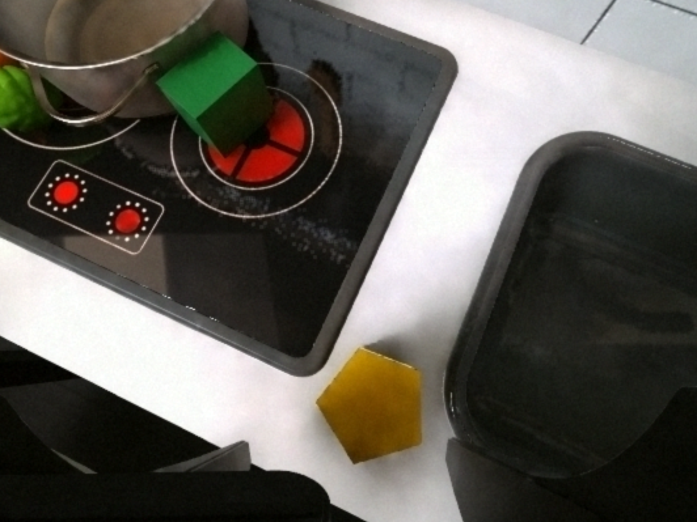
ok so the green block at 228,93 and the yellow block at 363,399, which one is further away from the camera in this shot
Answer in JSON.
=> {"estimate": "green block"}
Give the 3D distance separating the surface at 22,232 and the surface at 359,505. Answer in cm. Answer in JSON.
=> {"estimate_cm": 21.0}
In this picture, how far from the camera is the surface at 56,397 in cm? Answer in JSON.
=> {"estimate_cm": 72.8}
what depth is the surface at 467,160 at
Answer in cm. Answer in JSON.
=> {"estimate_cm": 20.5}
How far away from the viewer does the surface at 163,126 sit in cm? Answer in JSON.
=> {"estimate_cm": 21.0}
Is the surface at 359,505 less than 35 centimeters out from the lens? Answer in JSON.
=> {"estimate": true}
